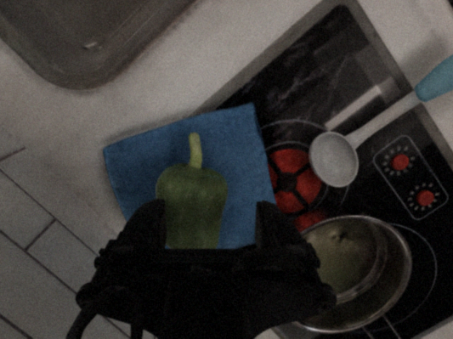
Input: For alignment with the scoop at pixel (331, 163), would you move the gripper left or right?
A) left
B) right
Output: B) right
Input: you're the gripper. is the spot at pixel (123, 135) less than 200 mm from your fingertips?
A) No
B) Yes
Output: B) Yes
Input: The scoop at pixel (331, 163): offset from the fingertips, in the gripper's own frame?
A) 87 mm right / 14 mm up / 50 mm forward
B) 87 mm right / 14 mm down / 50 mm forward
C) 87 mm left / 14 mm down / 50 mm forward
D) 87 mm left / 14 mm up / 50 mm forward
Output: A) 87 mm right / 14 mm up / 50 mm forward
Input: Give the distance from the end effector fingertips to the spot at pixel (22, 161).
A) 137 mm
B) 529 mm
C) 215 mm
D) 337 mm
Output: A) 137 mm
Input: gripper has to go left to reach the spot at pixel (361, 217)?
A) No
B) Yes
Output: A) No
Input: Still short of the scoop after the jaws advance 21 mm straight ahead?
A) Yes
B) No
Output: A) Yes
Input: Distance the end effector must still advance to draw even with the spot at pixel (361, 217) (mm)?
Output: 22 mm
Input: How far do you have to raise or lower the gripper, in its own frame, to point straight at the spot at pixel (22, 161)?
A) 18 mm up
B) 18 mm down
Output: A) 18 mm up
